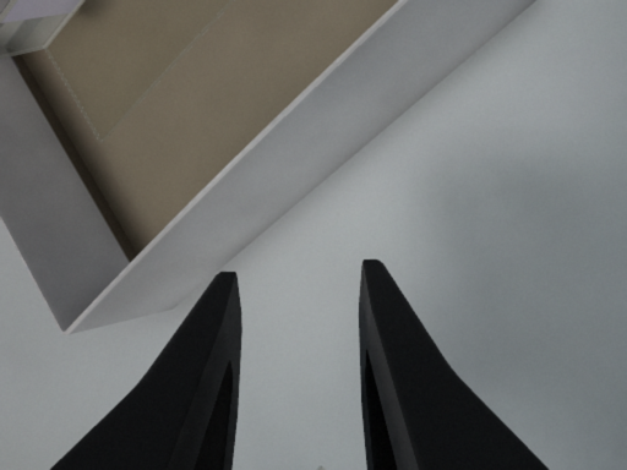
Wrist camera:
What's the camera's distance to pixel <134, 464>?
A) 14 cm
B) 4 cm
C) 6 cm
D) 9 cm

C) 6 cm

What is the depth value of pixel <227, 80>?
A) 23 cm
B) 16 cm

A) 23 cm

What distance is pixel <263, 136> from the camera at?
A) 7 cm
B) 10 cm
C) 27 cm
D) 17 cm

D) 17 cm

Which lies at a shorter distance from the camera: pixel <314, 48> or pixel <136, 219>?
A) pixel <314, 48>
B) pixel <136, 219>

A) pixel <314, 48>

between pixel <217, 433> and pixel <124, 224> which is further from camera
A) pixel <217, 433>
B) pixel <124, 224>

B) pixel <124, 224>

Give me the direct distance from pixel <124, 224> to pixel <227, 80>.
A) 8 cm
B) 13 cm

A) 8 cm

